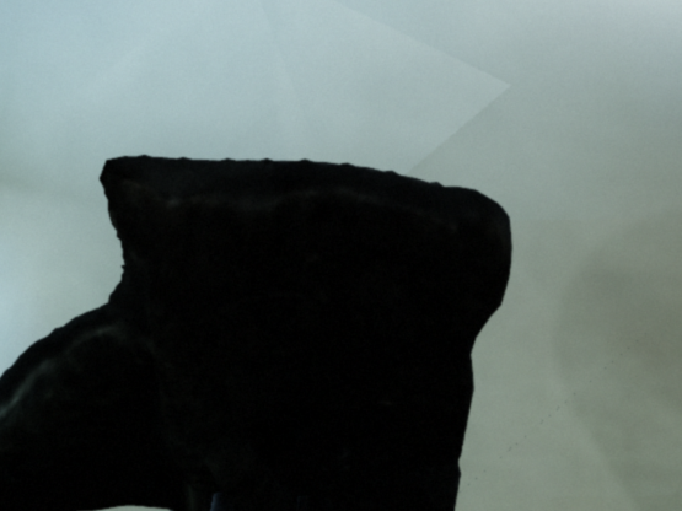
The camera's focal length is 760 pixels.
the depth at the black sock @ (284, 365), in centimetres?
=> ~16.0cm
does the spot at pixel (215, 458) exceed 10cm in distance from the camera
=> Yes
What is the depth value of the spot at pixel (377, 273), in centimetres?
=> ~16.6cm
